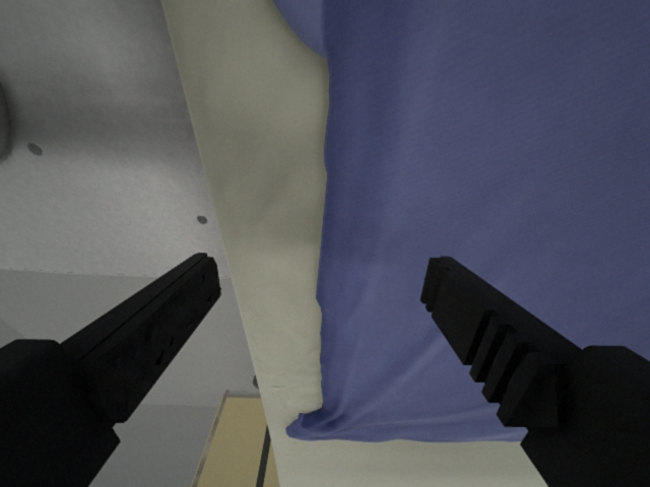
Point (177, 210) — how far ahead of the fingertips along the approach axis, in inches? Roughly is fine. Still 8 in.
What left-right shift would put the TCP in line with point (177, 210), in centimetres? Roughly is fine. 18 cm left, roughly.
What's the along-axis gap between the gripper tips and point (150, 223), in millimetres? 200 mm more.
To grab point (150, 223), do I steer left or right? I'd say left.
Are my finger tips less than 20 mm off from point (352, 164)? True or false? false
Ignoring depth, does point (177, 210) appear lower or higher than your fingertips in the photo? Point (177, 210) is higher in the photo.
